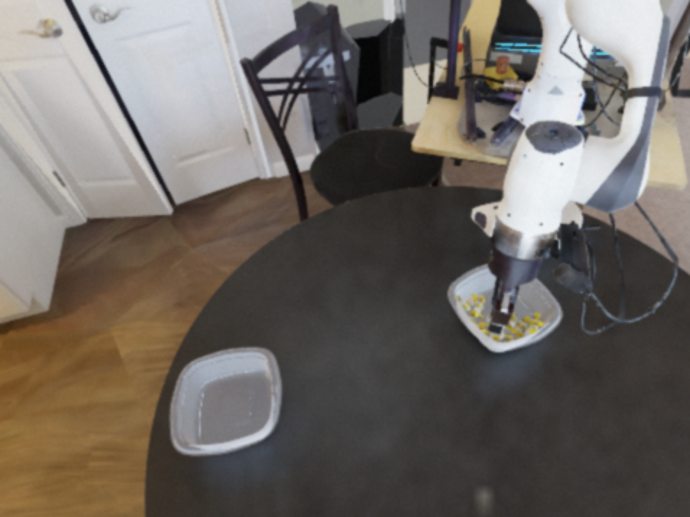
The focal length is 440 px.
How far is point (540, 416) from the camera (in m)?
0.705
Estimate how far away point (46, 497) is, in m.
1.390
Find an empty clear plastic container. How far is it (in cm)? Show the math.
Pixel: (214, 415)
Endpoints: (170, 405), (281, 397)
Apparent size = √((281 - 170)² + (405 - 397)²) = 111 px
Real size ≈ 18.0 cm
Depth = focal length · real size / apparent size = 440 · 18.0 / 111 = 71.4 cm
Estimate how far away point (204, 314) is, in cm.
89.6
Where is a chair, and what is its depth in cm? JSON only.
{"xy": [350, 171], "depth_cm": 163.5}
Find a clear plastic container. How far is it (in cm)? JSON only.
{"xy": [546, 305], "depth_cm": 79.5}
